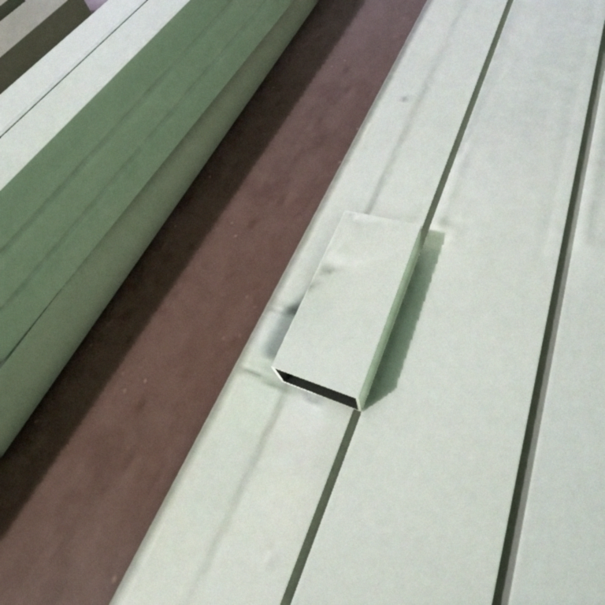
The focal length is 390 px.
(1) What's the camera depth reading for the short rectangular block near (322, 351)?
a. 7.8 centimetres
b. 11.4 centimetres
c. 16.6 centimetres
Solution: c. 16.6 centimetres
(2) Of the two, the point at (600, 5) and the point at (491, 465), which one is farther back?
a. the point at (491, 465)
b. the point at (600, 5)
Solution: b. the point at (600, 5)
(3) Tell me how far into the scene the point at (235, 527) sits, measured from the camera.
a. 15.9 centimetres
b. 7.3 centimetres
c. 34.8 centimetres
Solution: a. 15.9 centimetres
